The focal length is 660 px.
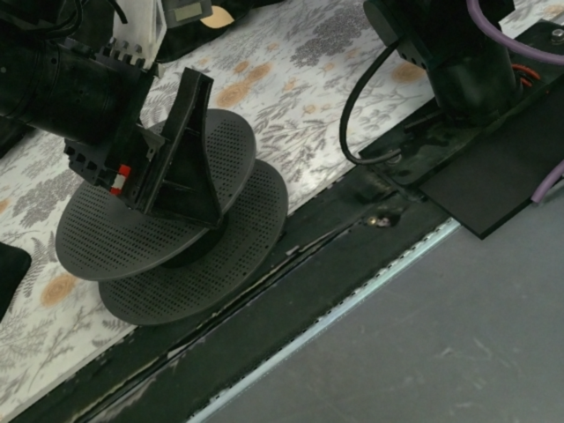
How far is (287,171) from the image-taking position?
62.0 centimetres

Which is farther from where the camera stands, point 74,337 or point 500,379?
point 74,337

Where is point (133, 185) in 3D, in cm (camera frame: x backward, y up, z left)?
(-44.1, 1.7, 9.9)

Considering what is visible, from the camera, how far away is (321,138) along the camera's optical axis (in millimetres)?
632

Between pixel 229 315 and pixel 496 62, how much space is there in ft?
0.916

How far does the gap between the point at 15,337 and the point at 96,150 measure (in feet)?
0.898

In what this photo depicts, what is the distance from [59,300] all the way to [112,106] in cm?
27.5

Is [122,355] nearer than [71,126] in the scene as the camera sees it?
No

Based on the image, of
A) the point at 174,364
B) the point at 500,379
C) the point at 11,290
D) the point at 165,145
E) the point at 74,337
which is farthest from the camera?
the point at 11,290

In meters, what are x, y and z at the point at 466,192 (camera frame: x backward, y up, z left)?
(-0.488, 0.014, -0.136)

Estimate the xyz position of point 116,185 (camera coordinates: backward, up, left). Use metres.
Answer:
(-0.443, 0.017, 0.111)

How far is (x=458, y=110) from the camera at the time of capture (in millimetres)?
519

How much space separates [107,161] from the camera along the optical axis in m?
0.440

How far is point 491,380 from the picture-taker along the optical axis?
388 millimetres

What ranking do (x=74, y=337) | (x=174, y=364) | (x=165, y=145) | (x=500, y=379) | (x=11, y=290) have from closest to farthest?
(x=500, y=379)
(x=165, y=145)
(x=174, y=364)
(x=74, y=337)
(x=11, y=290)

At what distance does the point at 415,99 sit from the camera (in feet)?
1.998

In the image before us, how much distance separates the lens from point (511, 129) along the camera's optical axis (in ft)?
1.679

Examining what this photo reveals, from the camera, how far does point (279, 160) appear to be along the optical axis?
0.637 metres

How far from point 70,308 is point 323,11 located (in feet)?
1.510

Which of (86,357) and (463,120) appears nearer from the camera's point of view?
(463,120)

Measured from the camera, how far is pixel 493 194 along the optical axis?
475 mm

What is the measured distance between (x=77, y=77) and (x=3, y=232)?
0.432 meters

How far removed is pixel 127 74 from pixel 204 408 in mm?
238
